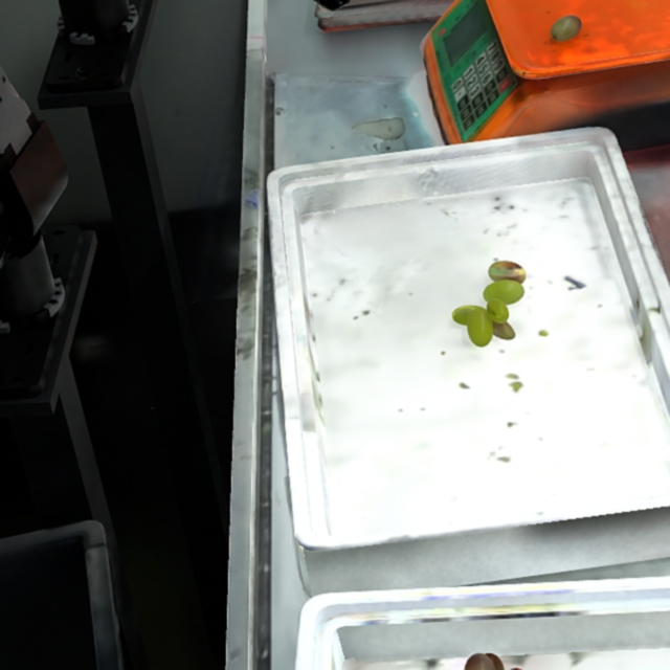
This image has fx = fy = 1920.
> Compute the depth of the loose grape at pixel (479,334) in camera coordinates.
Approx. 1.47 m
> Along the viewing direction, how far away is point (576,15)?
Approx. 1.66 m
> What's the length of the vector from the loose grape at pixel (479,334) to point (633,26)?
Approx. 0.34 m
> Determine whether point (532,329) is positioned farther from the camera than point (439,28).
No
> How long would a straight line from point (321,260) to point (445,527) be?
Approx. 0.38 m
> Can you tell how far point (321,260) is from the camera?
Approx. 1.59 m
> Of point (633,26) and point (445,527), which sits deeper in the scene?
Point (633,26)
